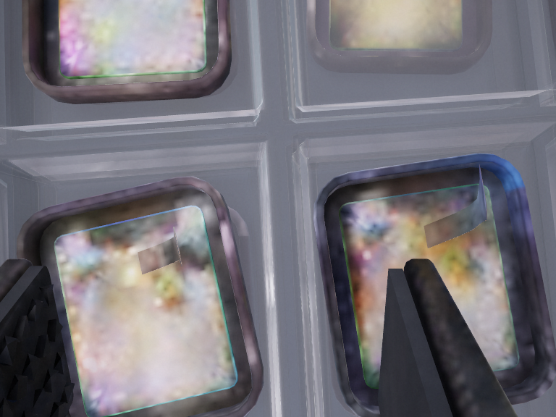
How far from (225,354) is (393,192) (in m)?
0.045

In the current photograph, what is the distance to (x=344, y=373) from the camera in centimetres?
10.2

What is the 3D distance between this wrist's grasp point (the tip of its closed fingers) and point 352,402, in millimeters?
31

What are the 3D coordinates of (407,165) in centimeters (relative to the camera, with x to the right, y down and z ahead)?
(2.4, -0.8, 10.5)

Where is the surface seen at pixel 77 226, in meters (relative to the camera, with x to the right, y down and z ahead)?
(-0.039, 0.003, 0.113)

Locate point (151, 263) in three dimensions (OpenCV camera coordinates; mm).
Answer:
(-24, 11, 111)

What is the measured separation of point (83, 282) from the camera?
111 millimetres

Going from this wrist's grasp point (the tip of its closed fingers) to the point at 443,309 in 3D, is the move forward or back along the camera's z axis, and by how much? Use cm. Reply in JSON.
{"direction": "back", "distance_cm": 1.8}

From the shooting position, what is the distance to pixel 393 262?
0.109 meters

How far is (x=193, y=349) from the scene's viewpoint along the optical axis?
109 millimetres

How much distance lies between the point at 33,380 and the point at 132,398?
0.036 meters

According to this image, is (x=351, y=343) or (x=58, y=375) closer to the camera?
(x=58, y=375)

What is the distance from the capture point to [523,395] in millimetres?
101

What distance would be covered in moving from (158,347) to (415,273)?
5.6 cm

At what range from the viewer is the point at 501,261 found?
0.357 feet

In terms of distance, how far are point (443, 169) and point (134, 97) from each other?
61mm

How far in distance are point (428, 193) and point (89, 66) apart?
72 millimetres

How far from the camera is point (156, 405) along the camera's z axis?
109 mm

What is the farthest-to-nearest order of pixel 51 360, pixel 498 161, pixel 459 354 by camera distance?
pixel 498 161 → pixel 51 360 → pixel 459 354

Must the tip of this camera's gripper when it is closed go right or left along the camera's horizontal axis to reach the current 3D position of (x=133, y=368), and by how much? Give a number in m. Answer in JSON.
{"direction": "left", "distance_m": 0.019}

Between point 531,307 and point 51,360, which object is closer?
point 51,360

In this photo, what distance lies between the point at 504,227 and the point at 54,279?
0.088 metres

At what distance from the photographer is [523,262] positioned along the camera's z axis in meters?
0.107

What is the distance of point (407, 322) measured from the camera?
0.068 m

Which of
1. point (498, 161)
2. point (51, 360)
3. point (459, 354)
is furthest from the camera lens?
point (498, 161)

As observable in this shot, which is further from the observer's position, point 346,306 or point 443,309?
point 346,306

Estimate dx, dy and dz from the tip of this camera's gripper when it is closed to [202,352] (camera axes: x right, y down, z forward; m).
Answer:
(-0.006, 0.008, 0.023)
